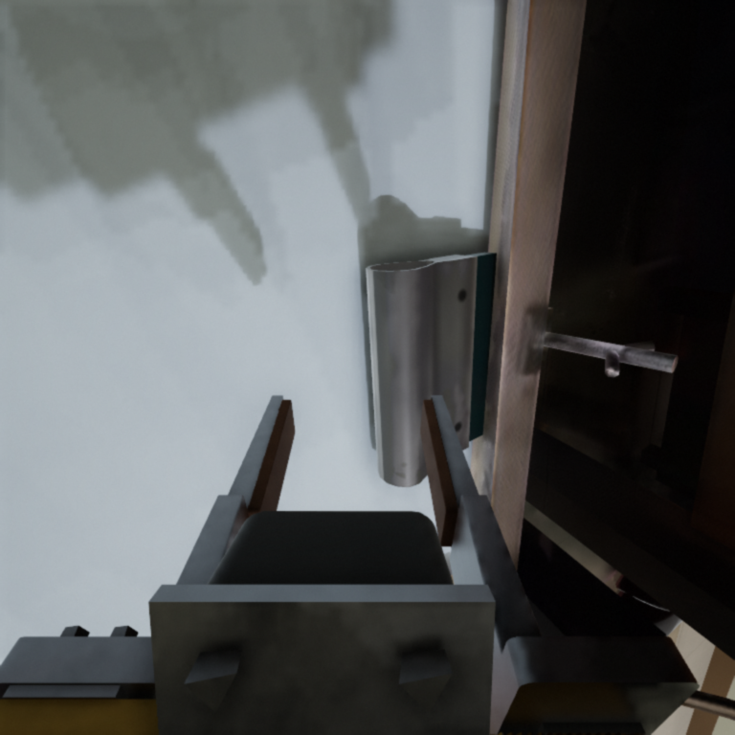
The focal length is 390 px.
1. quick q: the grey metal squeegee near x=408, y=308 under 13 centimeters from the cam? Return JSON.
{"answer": false}
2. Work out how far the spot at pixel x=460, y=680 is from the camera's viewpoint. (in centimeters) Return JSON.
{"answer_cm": 3}
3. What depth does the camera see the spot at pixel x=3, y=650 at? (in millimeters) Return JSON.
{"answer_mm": 171}
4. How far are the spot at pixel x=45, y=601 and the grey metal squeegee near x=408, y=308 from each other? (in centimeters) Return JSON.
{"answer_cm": 20}
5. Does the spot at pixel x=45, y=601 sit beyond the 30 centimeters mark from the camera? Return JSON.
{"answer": false}
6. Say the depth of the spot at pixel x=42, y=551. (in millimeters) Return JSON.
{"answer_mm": 166}
